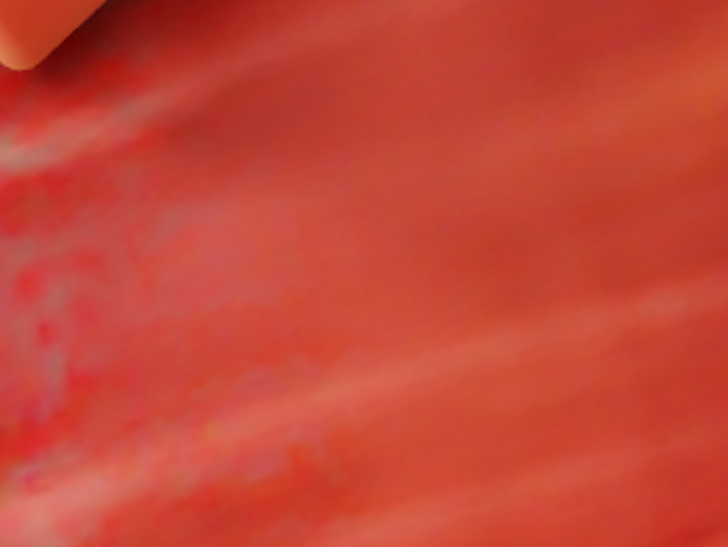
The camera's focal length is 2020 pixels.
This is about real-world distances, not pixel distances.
Calculate the distance from point column 495, row 542 to point column 726, row 51.
Point column 726, row 51 lies at a distance from point column 495, row 542 of about 0.059 meters.
Compute the depth of point column 313, row 420 in camera coordinates.
Looking through the camera, point column 313, row 420 is about 0.217 meters away.
For this image, is point column 495, row 542 less than 0.1 meters away from the camera? (yes/no)
no
Please estimate how far point column 90, row 149 lies from point column 313, row 420.
A straight line from point column 90, row 149 to point column 313, row 420 would be 0.039 meters long.
please estimate depth for point column 90, row 149
From where the picture was taken, point column 90, row 149 is about 0.222 meters away.
Distance from camera to point column 500, row 154: does it exceed 0.3 meters? (yes/no)
no
How far into the scene is point column 726, row 51, counting from the camera?
From where the picture was taken, point column 726, row 51 is about 0.220 meters away.
